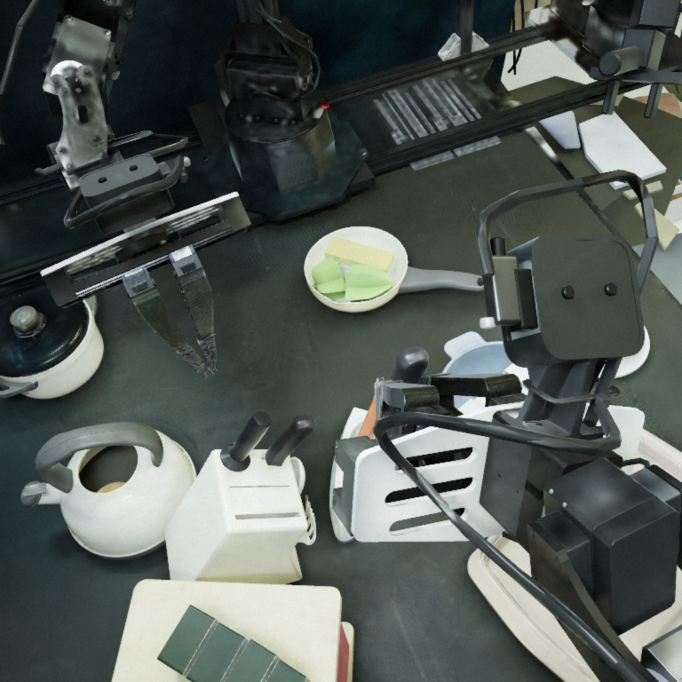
<question>depth check: pixel (238, 213) beyond the white kettle at (117, 535)? Return a boolean.</question>
<answer>false</answer>
<question>Guess how far pixel (434, 450) is from the lens.</question>
<answer>0.282m</answer>
<question>I'd like the distance from the camera to pixel (140, 66).</question>
<answer>0.914m</answer>
<question>Pixel (118, 582) closer than 0.3m to the lens? Return a boolean.</question>
<answer>false</answer>
<question>Which one's further back, pixel (318, 621) or pixel (36, 622)?</question>
<answer>pixel (36, 622)</answer>
